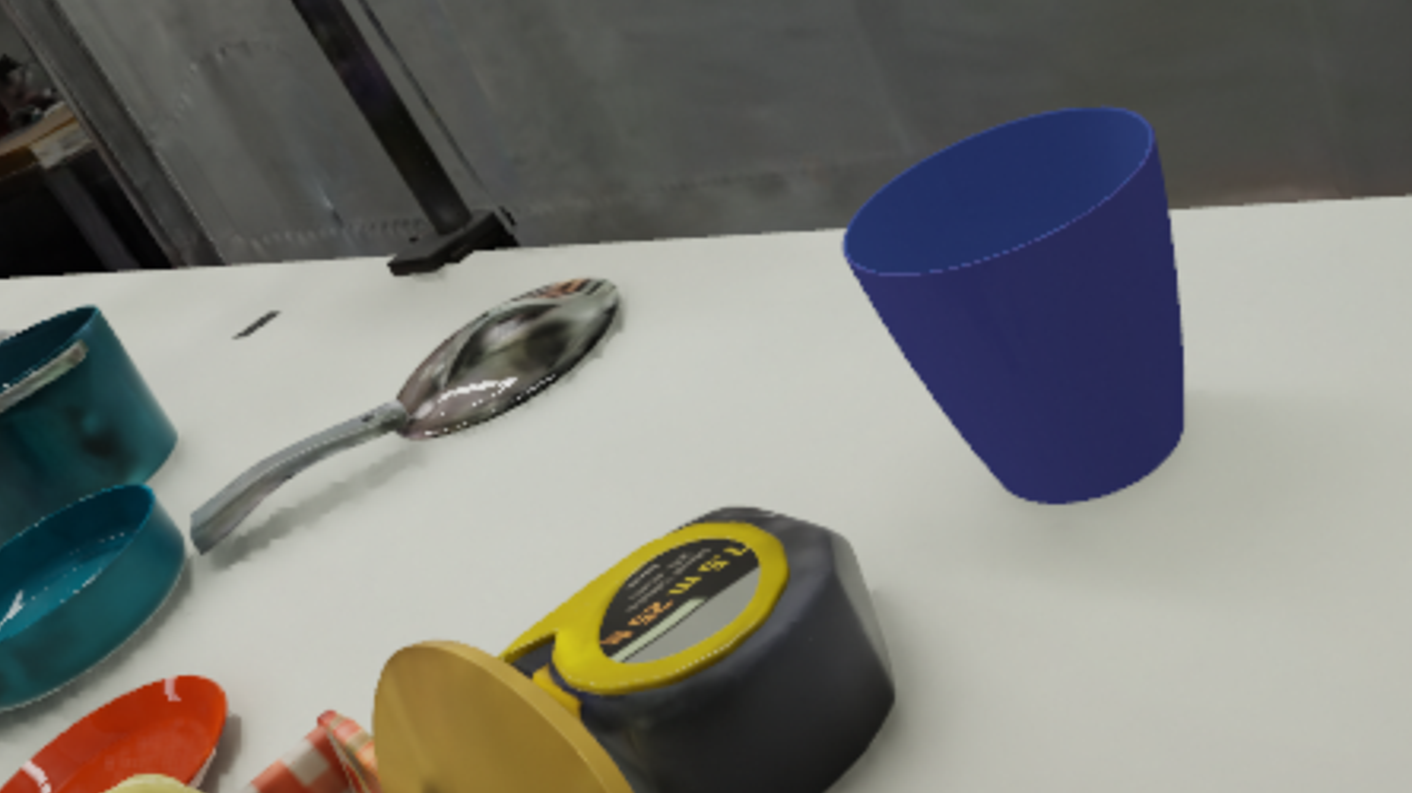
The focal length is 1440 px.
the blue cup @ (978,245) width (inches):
2.6
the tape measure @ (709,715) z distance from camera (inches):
11.8
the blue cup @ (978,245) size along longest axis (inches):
4.0
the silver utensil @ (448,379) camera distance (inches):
24.2
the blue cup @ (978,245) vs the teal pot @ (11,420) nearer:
blue cup
